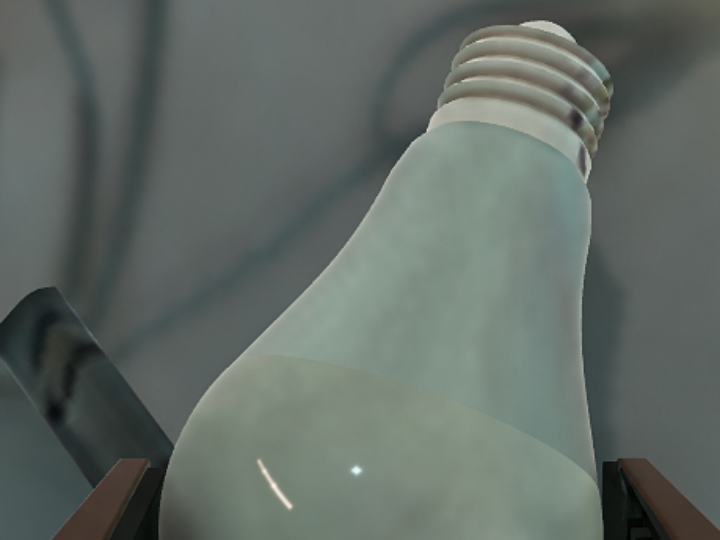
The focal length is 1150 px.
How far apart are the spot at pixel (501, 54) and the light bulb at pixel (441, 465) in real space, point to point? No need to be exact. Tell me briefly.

Around 7 cm, point to point.

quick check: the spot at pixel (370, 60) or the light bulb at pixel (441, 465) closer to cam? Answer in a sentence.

It's the light bulb at pixel (441, 465).

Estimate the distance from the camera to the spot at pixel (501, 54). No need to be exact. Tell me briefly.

Approximately 17 cm.

